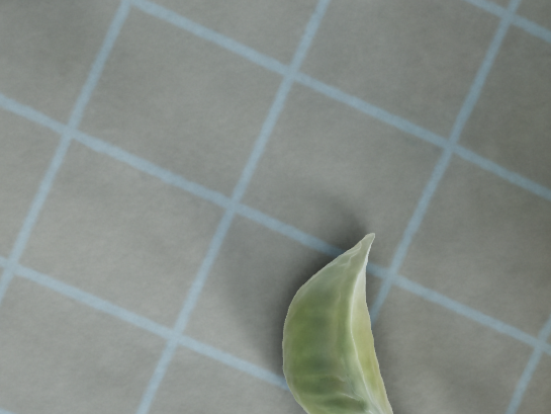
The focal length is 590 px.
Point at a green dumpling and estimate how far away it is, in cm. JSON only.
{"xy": [331, 338], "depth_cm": 13.7}
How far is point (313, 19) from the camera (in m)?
0.159
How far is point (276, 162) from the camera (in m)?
0.160
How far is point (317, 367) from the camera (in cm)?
14.0
